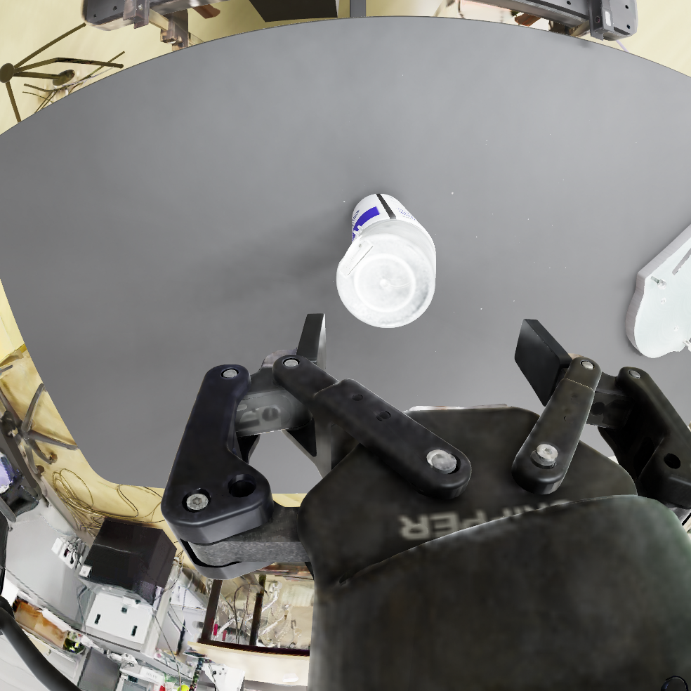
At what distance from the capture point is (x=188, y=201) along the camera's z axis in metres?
0.388

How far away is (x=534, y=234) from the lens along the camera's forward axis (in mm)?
399

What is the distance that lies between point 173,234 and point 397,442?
1.395 feet

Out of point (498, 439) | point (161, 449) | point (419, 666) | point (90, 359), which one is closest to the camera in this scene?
point (419, 666)

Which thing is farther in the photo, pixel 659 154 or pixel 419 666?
pixel 659 154

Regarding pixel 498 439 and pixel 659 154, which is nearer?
pixel 498 439

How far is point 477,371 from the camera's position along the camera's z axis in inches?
19.49

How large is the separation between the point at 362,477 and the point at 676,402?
0.796m

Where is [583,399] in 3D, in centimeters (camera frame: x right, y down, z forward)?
(6.5, 1.5, 8.7)

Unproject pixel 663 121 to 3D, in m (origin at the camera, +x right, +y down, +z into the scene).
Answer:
(0.420, -0.299, 0.304)

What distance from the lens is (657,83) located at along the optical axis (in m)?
0.279

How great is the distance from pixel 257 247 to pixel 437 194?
0.214 metres

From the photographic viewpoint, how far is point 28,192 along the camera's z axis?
36.4 centimetres

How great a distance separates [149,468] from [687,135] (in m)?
1.044

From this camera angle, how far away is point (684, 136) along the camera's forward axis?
307 mm

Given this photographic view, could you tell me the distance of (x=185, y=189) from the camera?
1.250ft

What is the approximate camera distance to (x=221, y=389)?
101 millimetres
